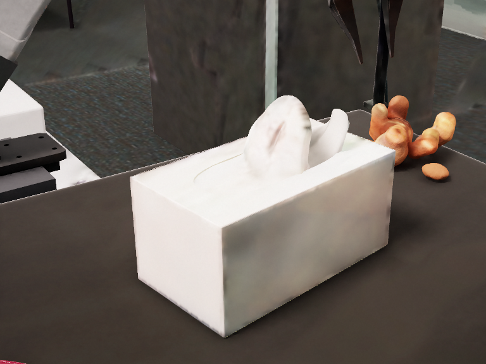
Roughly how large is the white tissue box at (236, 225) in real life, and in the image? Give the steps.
Actual span ≈ 24.1 cm
Edges: (138, 278), (384, 146)
Span in pixels = √((384 - 138)² + (278 - 146)²) = 279 px
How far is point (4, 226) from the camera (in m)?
0.730
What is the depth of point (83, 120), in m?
2.454
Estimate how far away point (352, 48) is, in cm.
193.6
